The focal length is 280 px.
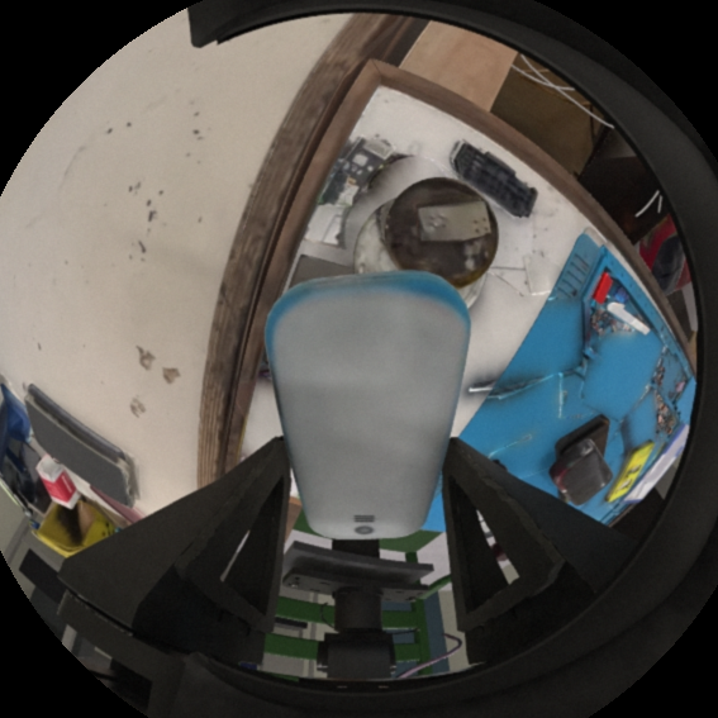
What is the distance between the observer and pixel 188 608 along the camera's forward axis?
0.03 m

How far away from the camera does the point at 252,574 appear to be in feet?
0.21

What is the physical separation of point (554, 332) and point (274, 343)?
192 mm

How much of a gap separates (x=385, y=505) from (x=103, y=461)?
0.29 m

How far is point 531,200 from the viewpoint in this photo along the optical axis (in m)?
0.13

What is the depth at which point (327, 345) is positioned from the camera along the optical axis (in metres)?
0.07

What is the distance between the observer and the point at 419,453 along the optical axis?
86 millimetres

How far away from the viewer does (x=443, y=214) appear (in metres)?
0.11

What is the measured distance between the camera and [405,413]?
0.08 metres

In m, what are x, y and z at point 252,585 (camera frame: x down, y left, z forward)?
(0.067, 0.033, 0.061)

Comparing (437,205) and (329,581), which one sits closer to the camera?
(437,205)

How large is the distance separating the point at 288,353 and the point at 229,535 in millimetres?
45

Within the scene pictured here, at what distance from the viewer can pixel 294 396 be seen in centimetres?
7.7

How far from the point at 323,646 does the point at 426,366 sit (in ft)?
1.15

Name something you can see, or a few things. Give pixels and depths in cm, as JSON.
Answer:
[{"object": "black phone", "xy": [599, 431], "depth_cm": 19.7}, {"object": "small round tin", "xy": [462, 247], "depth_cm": 12.4}, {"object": "white phone", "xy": [395, 364], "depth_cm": 7.1}]

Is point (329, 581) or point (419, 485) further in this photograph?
point (329, 581)

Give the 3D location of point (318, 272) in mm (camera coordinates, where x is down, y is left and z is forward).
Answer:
(-45, 21, 142)

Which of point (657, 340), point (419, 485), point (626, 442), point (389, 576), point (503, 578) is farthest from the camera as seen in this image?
point (389, 576)
